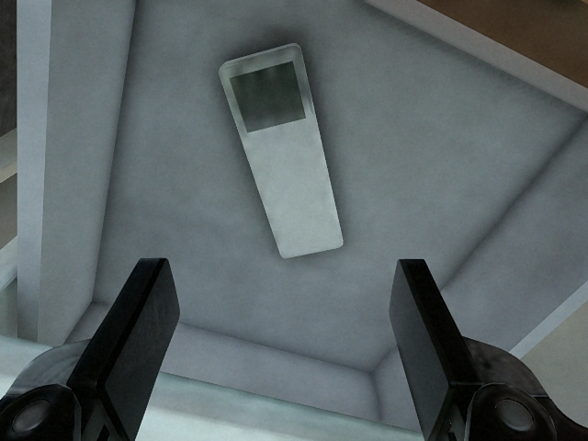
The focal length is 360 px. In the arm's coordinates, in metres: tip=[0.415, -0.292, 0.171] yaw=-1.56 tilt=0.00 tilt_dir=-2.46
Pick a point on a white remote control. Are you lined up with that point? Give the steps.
White remote control: pixel (268, 131)
Going straight down, the gripper lands at: (287, 148)
Gap right in the picture ≈ -0.010 m
Gap up in the picture ≈ 0.009 m
Picture right, in the arm's axes = (cos(yaw), sin(yaw)) = (cos(-1.56), sin(-1.56)) = (0.011, -1.000)
Picture up, in the arm's axes = (-sin(yaw), cos(yaw)) = (1.000, 0.011)
Move = gap right × picture right + gap up × picture up = -0.010 × (0.011, -1.000) + 0.009 × (1.000, 0.011) = (0.009, 0.010) m
Target = tip + move = (0.415, -0.292) + (0.009, 0.010) = (0.424, -0.282) m
Distance to move = √(0.009² + 0.010²) = 0.013 m
Lined up (within 0.02 m)? 0.013 < 0.02, so yes
